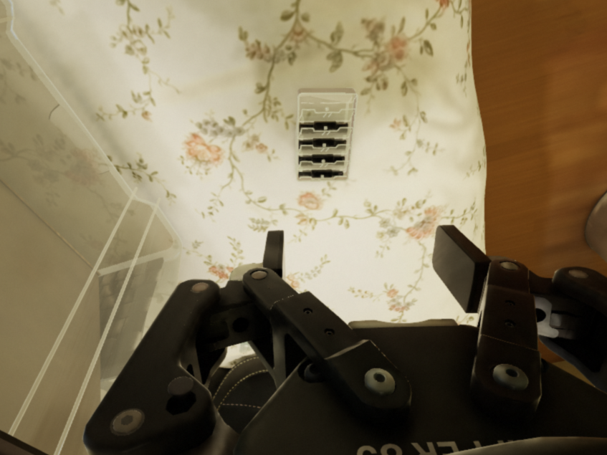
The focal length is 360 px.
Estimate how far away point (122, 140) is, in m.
0.306
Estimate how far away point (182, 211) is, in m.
0.356
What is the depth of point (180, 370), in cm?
8.1
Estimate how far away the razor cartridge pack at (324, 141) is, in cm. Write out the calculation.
Actual span: about 7.8 cm
Edge pixels: (323, 181), (327, 88)
Span in the image = sqrt((327 - 323)^2 + (181 - 88)^2) = 93 px
Depth = focal length * actual span / span in the image = 360 * 7.8 / 93 = 30.2 cm
